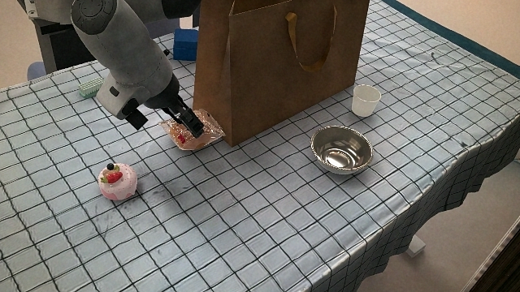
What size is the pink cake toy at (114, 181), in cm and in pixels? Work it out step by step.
Real span ~ 6.7 cm
Opposite edges: (98, 181), (137, 181)
Span in pixels = 137 - 98 = 39 px
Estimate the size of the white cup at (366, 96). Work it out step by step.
Real span ~ 7.6 cm
Opposite edges: (364, 116), (368, 85)
Span in pixels = sqrt((368 - 364)**2 + (116 - 85)**2) = 31 px
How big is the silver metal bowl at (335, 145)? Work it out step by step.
Real span ~ 13.0 cm
Opposite edges: (311, 150), (373, 150)
Span in pixels = 373 - 311 = 62 px
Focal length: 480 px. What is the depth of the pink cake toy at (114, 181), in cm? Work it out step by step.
Distance = focal length * real span / span in pixels = 480 * 6.7 / 39 = 82.5 cm
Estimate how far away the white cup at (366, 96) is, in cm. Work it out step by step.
Distance = focal length * real span / span in pixels = 480 * 7.6 / 31 = 117.7 cm
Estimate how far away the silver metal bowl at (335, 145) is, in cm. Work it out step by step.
Distance = focal length * real span / span in pixels = 480 * 13.0 / 62 = 100.6 cm
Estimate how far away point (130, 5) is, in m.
0.723
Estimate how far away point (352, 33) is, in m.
1.085
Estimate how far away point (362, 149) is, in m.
1.009
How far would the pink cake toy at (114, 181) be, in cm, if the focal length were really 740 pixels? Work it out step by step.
Distance = focal length * real span / span in pixels = 740 * 6.7 / 39 = 127.1 cm
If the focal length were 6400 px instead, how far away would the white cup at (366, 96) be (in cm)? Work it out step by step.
Distance = focal length * real span / span in pixels = 6400 * 7.6 / 31 = 1569.0 cm
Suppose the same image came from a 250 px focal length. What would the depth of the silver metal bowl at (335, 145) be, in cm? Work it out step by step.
Distance = focal length * real span / span in pixels = 250 * 13.0 / 62 = 52.4 cm
